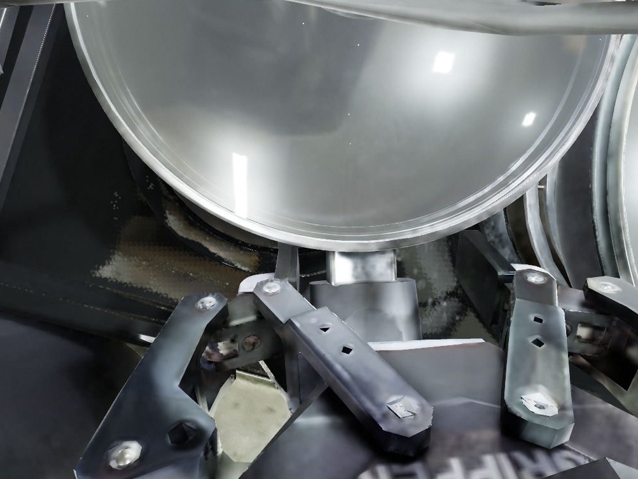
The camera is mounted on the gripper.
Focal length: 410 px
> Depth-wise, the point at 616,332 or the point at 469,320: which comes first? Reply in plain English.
In the depth comparison of the point at 616,332 and the point at 469,320, the closer one is the point at 616,332.
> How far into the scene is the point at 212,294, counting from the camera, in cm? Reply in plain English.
Measured from the camera, the point at 212,294 is 11.9cm away.
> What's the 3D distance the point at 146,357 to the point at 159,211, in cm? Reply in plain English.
Taking depth into account, the point at 146,357 and the point at 159,211 are 14.6cm apart.
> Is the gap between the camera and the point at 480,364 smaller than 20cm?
yes
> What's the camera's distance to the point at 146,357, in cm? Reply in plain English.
The estimated depth of the point at 146,357 from the camera is 9.4cm.
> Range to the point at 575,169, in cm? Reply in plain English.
The point at 575,169 sits 19.1cm from the camera.
